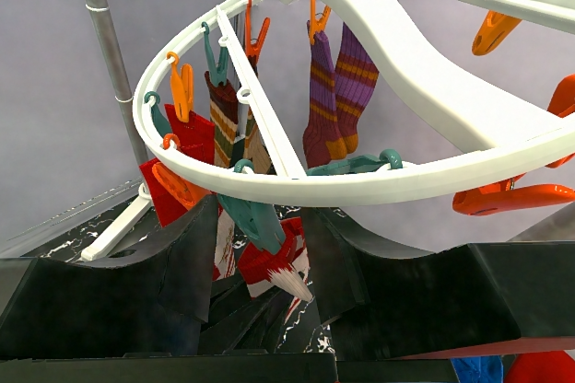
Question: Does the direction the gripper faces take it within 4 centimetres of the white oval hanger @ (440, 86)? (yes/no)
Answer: no

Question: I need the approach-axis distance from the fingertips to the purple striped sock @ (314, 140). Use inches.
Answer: about 10.9 inches

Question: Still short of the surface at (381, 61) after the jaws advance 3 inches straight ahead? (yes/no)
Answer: no

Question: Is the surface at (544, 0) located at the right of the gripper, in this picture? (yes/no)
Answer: yes

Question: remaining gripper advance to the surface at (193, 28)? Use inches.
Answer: about 8.9 inches

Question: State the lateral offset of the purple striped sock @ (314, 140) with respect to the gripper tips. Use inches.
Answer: right by 4.2 inches

